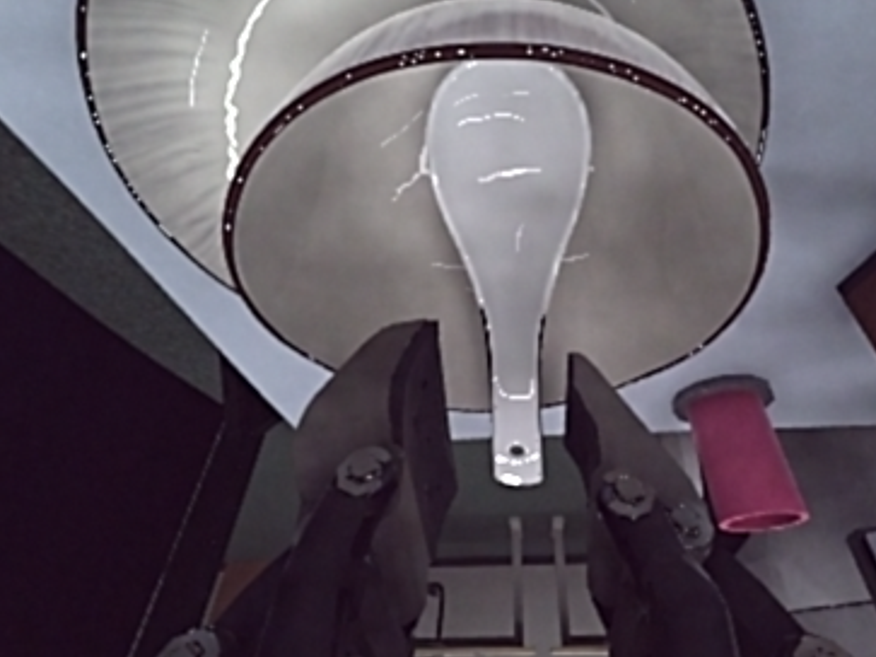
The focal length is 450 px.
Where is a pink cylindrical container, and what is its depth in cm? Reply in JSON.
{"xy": [732, 416], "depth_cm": 27.2}
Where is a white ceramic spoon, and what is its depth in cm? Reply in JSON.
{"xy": [524, 148], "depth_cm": 12.7}
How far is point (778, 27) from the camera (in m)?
0.128
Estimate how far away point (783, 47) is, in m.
0.133
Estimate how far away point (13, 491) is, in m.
1.074
